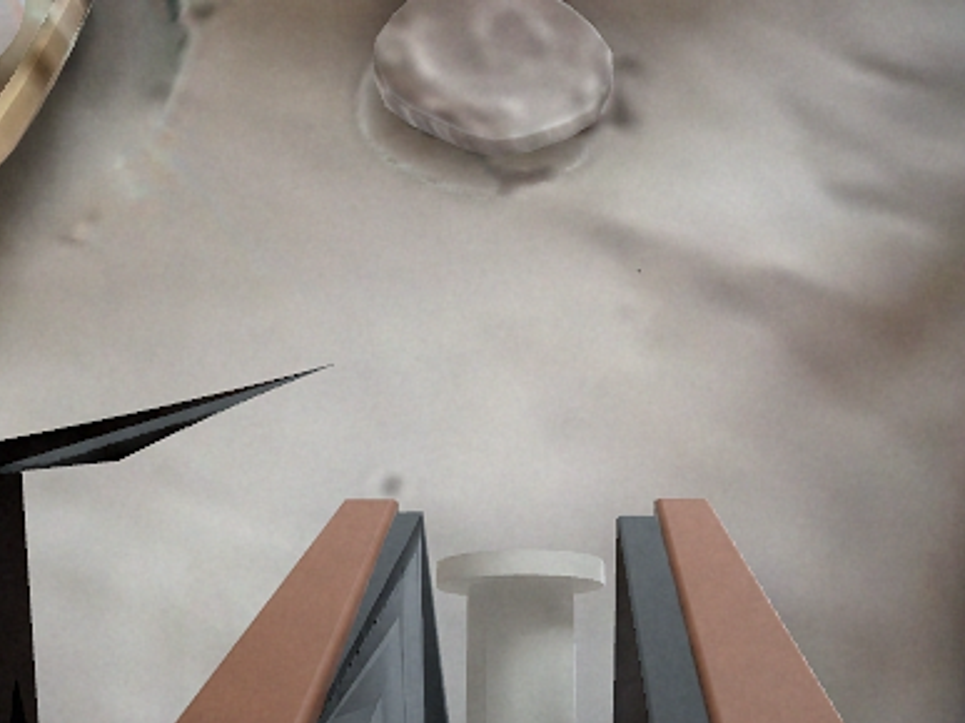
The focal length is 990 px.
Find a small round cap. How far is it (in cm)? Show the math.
Position in the image: (450, 71)
Endpoints: (374, 78), (613, 78)
Size in pixels = 613 − 374 = 239 px
Physical size ≈ 3.3 cm
Distance from the camera = focal length × physical size ÷ size in pixels = 990 × 3.3 ÷ 239 = 13.7 cm
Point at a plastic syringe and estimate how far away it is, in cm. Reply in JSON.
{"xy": [504, 599], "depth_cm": 8.1}
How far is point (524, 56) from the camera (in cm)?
14.0
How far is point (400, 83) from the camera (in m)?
0.139
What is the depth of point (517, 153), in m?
0.139
